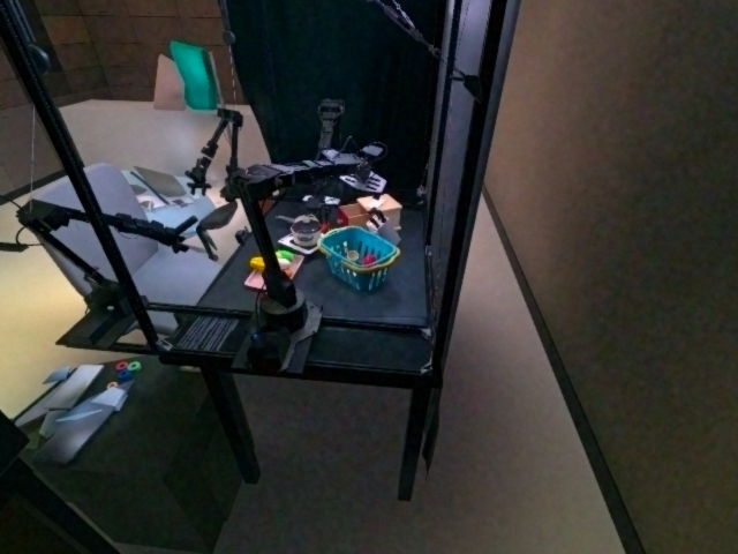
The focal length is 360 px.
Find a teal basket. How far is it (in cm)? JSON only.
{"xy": [340, 236], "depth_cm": 129.9}
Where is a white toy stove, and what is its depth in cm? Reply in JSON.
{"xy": [302, 251], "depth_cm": 136.2}
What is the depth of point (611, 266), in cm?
147.8
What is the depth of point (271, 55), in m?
1.622
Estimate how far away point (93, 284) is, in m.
1.021
